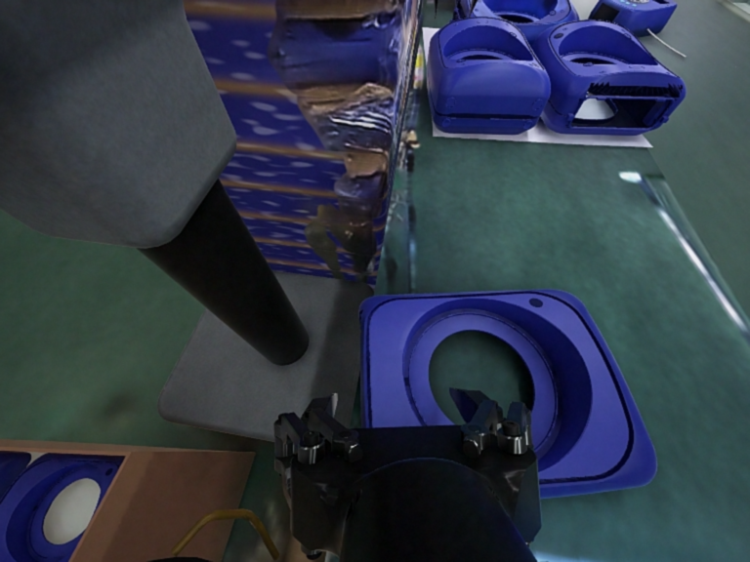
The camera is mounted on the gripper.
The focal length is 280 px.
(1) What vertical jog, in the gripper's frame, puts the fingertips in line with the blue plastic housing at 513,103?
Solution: Viewed through the wrist-mounted camera, the blue plastic housing at 513,103 is displaced vertically from the gripper's boresight by 14.4 in up.
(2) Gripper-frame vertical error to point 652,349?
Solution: The up/down offset of point 652,349 from the tool axis, in the gripper frame, is 1.0 in up.
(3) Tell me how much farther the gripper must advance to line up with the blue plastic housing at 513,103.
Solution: To be level with the blue plastic housing at 513,103, the gripper must still advance 6.4 in.
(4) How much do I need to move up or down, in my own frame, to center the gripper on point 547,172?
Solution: The vertical component of point 547,172's offset from the gripper axis, in the wrist image, is 10.5 in up.
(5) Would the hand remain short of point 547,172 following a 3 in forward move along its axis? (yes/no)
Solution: Yes.
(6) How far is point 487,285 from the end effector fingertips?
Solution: Point 487,285 sits 6.7 in from the gripper's fingertips.
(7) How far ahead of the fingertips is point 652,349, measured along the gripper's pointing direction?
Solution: The remaining forward travel before the fingers are even with point 652,349 is 2.0 in.
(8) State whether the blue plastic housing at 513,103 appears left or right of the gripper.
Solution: Relative to my fingers, the blue plastic housing at 513,103 is on my right.
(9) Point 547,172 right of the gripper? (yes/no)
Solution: Yes.
